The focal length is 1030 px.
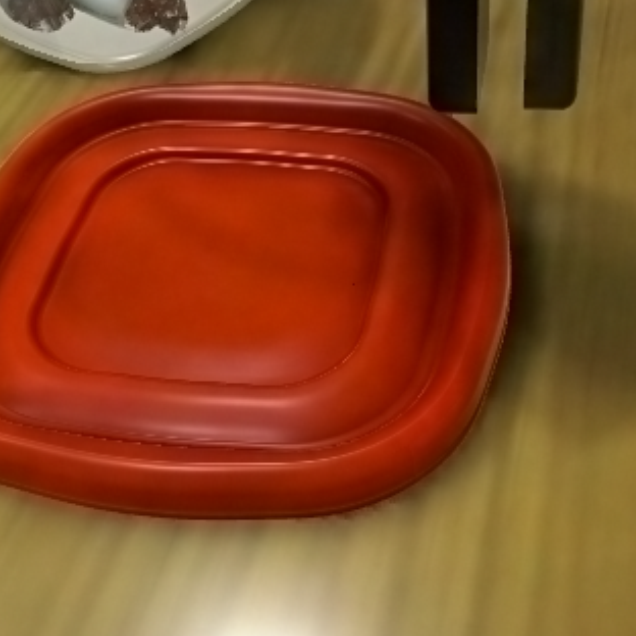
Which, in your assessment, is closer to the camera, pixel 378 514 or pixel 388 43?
pixel 378 514

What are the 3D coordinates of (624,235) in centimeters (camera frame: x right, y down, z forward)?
(6.3, -1.7, 21.4)

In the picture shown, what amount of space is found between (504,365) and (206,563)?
66 millimetres

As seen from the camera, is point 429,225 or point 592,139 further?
point 592,139

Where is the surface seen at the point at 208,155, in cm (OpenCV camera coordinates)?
(-2.4, -3.6, 23.3)

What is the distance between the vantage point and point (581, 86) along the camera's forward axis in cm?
25.1

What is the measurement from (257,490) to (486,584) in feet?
0.13

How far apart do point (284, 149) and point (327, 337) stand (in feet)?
0.18

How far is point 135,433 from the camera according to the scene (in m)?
0.18

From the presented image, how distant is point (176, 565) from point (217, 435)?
0.02m

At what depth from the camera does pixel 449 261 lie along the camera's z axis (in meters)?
0.20

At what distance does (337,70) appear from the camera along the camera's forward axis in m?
0.26

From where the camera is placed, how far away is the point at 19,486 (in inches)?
7.03

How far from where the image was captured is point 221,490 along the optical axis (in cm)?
16.7

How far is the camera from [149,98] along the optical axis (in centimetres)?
24.4

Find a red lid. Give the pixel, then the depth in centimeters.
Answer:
(188, 215), 22.0 centimeters

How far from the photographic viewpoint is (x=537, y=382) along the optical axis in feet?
0.62
